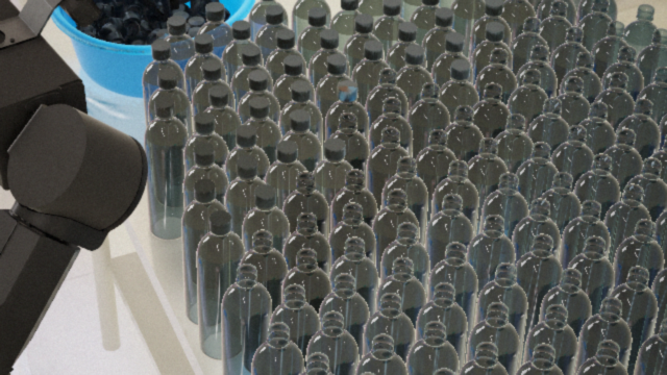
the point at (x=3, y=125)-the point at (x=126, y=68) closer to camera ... point at (x=3, y=125)
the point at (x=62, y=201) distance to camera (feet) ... 5.2
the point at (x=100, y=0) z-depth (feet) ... 8.2
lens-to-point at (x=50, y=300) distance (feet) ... 5.4
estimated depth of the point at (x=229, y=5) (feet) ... 8.3
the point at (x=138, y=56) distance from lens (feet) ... 7.6
